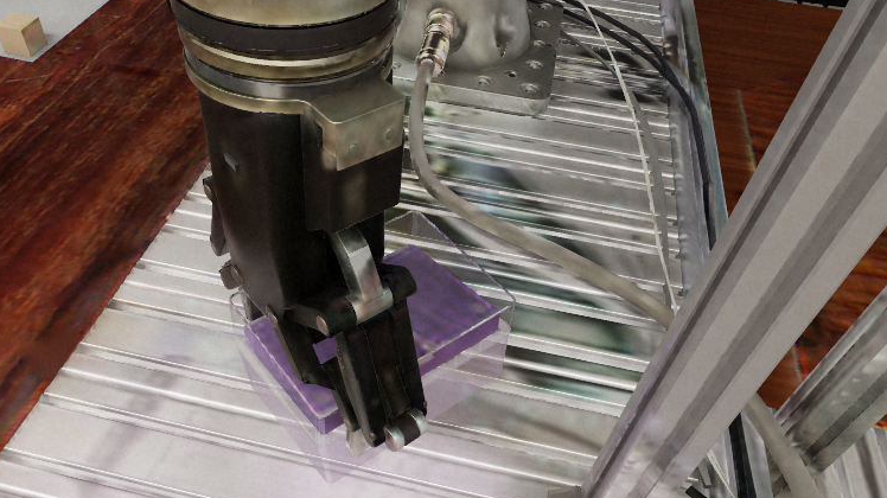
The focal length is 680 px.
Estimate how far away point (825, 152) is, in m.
0.179
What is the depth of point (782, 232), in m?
0.199
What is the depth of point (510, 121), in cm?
64.9
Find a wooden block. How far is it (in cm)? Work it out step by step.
Pixel: (27, 38)
Opposite edges: (12, 12), (30, 58)
Apparent span = sqrt((30 - 12)**2 + (58 - 12)**2) = 49 px
Real span ~ 4.9 cm
Depth = focal length * real span / apparent span = 680 * 4.9 / 49 = 68.0 cm
